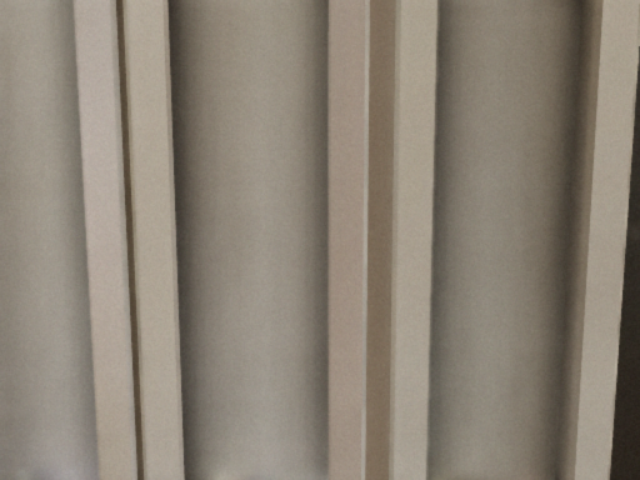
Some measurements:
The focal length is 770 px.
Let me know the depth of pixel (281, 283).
about 80 mm
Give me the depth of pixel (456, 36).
about 75 mm
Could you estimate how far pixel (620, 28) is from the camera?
about 64 mm
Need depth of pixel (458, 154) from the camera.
about 77 mm
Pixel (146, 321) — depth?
about 68 mm
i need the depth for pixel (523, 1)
about 75 mm
